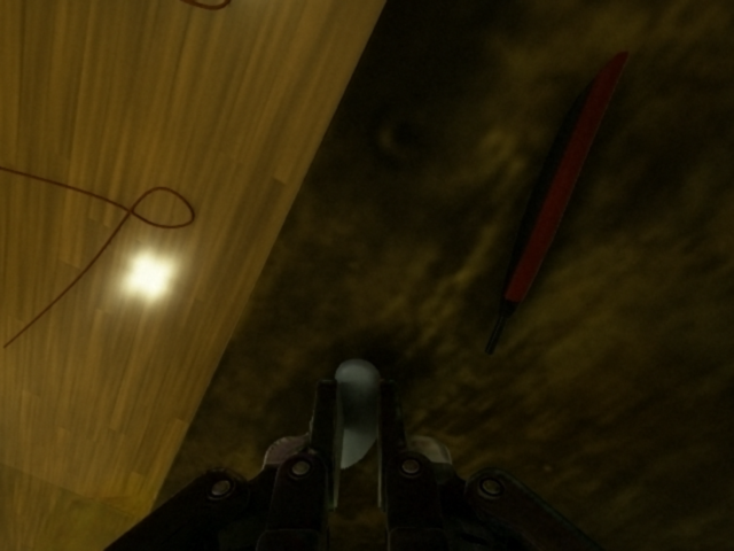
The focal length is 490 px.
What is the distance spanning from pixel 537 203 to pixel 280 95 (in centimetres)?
84.7

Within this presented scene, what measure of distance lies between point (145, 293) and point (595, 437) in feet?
3.991

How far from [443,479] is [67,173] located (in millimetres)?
1173

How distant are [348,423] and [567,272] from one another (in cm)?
8.6

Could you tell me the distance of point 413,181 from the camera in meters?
0.129

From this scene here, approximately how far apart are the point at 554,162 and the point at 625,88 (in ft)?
0.072

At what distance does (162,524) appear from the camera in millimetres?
104

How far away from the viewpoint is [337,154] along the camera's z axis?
12.8cm

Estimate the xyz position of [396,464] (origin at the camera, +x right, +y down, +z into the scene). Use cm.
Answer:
(0.7, 4.7, 12.0)

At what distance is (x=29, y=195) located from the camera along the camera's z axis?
109.8 cm

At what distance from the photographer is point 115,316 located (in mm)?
1273

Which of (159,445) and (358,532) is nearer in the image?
(358,532)

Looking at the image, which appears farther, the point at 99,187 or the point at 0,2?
the point at 99,187

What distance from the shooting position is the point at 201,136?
3.117ft

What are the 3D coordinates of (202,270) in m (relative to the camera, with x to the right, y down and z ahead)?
(-0.386, -0.012, 1.139)

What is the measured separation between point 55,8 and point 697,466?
3.606 feet

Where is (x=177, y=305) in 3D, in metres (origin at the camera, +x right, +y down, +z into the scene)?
(-0.476, 0.076, 1.217)

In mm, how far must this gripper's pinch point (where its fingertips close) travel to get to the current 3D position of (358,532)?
105

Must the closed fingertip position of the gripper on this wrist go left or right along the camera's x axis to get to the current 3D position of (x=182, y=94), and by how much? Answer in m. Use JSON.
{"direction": "left", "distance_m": 0.342}

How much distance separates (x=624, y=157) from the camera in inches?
4.61

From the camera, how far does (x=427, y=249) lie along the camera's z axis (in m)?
0.140

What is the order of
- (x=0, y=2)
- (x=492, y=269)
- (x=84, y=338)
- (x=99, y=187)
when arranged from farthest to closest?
(x=84, y=338) > (x=99, y=187) > (x=0, y=2) > (x=492, y=269)

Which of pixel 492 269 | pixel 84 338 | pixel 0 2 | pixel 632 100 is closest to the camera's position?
pixel 632 100

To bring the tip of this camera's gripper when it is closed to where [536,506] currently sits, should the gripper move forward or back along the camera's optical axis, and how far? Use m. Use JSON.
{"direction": "back", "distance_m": 0.057}

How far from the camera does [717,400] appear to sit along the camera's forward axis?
0.505 feet

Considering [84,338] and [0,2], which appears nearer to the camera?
[0,2]

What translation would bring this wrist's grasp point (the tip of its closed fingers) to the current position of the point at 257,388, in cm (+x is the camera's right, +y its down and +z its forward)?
(-3.9, 0.0, 2.1)
